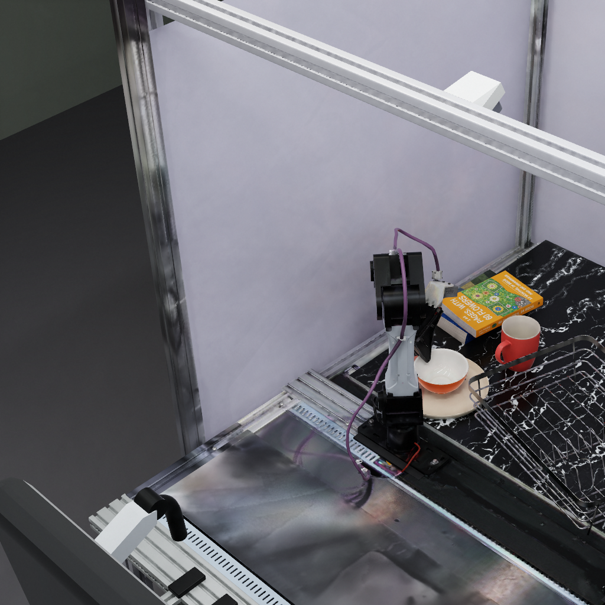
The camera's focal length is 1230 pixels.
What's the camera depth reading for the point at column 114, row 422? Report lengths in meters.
3.76
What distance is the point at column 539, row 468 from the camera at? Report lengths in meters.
2.46
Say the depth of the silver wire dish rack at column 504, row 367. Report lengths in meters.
2.54
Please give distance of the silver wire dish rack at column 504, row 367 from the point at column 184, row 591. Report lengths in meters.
0.80
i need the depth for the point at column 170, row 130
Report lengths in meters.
2.15
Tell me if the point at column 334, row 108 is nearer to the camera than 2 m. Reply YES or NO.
NO
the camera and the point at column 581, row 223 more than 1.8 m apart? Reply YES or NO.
YES
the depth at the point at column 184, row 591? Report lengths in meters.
2.23
